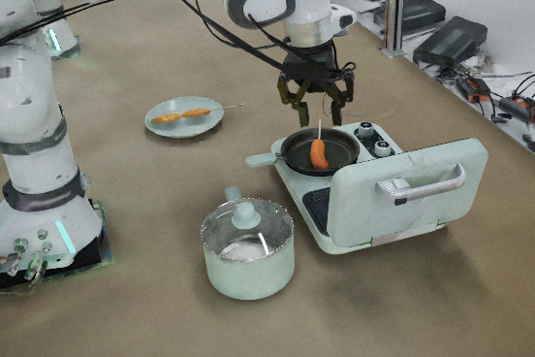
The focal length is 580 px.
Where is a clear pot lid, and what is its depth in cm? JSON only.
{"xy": [260, 227], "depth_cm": 95.7}
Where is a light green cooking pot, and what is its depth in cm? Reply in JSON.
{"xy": [248, 272], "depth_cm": 93.2}
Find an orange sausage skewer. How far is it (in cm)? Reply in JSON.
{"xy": [319, 157], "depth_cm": 117.9}
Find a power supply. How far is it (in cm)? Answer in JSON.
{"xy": [460, 44], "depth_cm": 170.0}
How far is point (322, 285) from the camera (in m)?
0.99
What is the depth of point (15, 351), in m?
0.91
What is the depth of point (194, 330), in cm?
92.6
